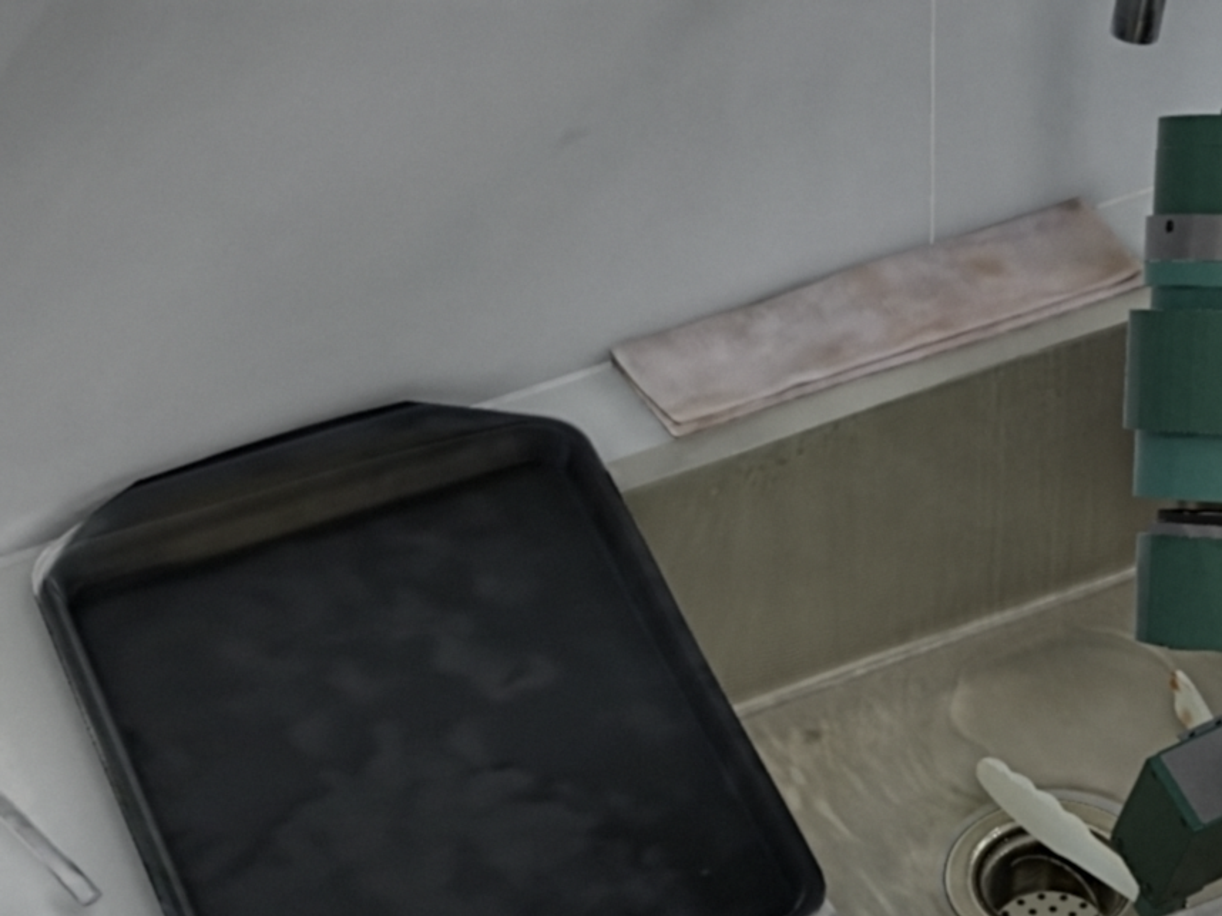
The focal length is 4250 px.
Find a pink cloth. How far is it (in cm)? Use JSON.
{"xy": [942, 288], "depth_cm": 222.5}
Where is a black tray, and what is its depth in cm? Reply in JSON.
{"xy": [541, 832], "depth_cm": 196.4}
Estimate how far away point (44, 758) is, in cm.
200.4
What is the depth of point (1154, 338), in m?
1.249
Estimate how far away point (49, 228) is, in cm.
197.3
